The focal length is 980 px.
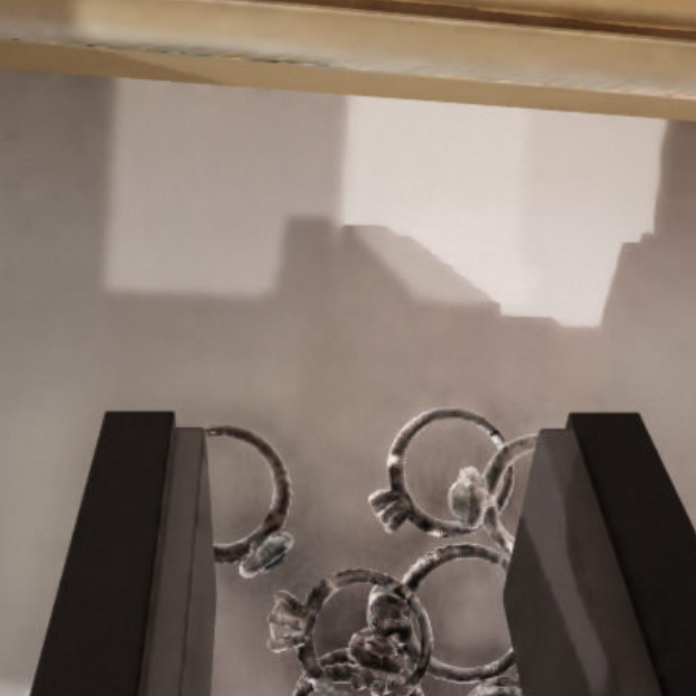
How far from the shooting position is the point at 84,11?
81 millimetres

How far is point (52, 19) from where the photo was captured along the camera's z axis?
0.264 feet

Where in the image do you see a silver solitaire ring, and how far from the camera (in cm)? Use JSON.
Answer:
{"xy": [387, 507], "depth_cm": 14.6}

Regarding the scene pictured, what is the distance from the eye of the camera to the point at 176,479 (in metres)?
0.087

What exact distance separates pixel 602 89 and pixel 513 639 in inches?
2.25

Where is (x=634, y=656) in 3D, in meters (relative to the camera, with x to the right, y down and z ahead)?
(0.021, 0.023, 0.076)

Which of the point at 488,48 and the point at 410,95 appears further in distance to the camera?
the point at 410,95

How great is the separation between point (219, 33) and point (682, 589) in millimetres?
60

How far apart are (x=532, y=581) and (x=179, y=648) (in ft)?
0.127

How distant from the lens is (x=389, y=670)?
14.5 centimetres

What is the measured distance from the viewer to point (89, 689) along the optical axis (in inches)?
2.75

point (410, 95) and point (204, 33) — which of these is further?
point (410, 95)

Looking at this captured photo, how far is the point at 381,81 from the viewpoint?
99 mm

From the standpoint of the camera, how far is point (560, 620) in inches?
3.47

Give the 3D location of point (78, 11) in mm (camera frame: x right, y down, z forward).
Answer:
(-23, -29, 81)

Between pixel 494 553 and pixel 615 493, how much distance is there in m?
0.065

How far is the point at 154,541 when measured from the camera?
8.0 cm
